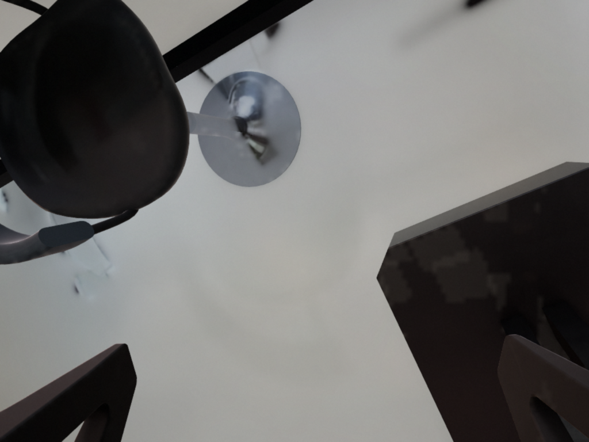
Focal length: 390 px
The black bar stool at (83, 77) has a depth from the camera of 690 millimeters.
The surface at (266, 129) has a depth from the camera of 1268 millimeters.
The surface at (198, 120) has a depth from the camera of 998 millimeters.
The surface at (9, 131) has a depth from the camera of 732 millimeters.
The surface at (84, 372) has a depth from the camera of 87 millimeters.
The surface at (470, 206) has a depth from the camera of 1041 millimeters.
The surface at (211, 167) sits 1380 millimeters from the camera.
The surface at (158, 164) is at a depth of 671 millimeters.
